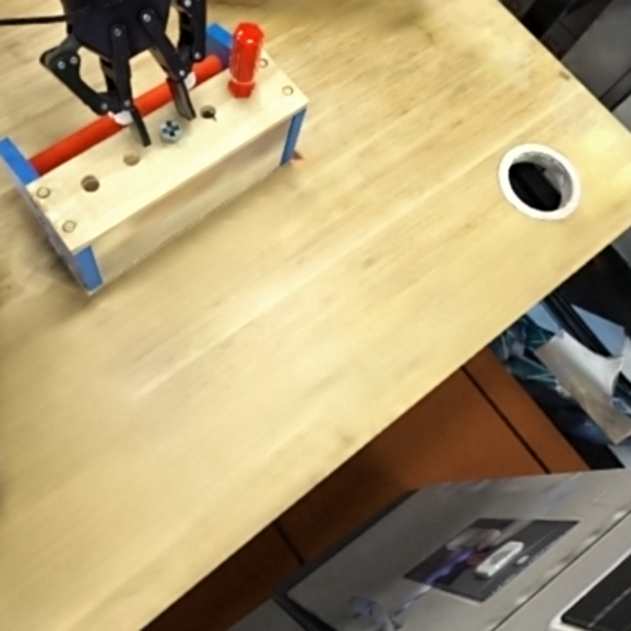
> What's the z-distance of pixel column 457, row 132 from the camera? Report lengths in cm. Round it.
roughly 76 cm
> Where along the depth axis is the table grommet at column 567, row 175, counting from the camera? Report lengths in cm. Round it.
roughly 78 cm
> How far is pixel column 69, row 612 from where the picture was taken? Report lengths in cm. Round it.
roughly 58 cm
